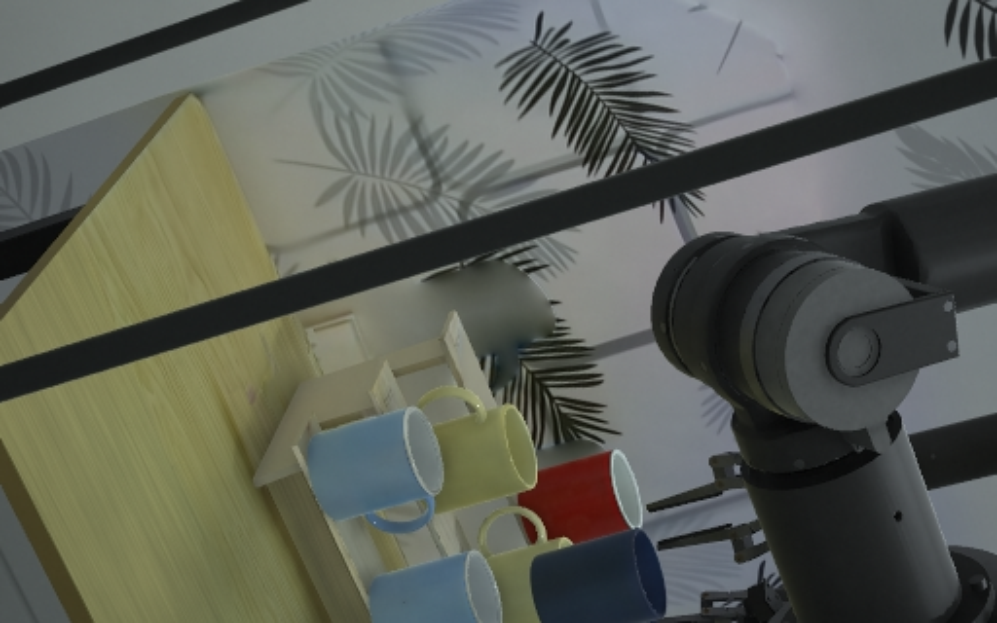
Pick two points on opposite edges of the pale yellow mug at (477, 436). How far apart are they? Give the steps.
Real span ≈ 10.3 cm
Opposite edges: (470, 391), (488, 502)
Apparent span = √((488 − 470)² + (502 − 391)²) = 112 px
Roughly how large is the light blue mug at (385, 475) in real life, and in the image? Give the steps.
Real span ≈ 12.0 cm
Opposite edges: (315, 496), (441, 460)
Apparent span = √((441 − 315)² + (496 − 460)²) = 131 px
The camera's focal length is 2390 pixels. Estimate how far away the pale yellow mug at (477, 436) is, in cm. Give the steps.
Depth = focal length × real span / apparent span = 2390 × 10.3 / 112 = 219.8 cm
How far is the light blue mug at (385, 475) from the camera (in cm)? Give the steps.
Depth = focal length × real span / apparent span = 2390 × 12.0 / 131 = 218.9 cm
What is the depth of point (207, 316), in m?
1.417
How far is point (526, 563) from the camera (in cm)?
217.4
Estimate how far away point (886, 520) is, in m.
1.415
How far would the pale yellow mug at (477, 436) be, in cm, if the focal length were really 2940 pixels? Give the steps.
Depth = focal length × real span / apparent span = 2940 × 10.3 / 112 = 270.4 cm
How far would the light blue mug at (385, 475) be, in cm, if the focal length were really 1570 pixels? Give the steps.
Depth = focal length × real span / apparent span = 1570 × 12.0 / 131 = 143.8 cm
